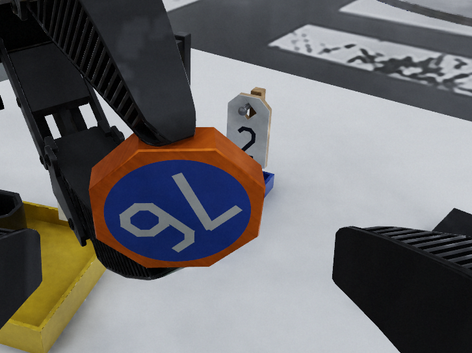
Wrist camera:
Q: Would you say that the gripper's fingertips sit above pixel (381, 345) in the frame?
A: yes
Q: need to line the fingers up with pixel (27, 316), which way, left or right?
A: left
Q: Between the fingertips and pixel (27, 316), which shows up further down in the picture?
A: pixel (27, 316)
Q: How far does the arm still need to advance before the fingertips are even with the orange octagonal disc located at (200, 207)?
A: 20 millimetres
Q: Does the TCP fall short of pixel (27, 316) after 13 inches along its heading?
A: no
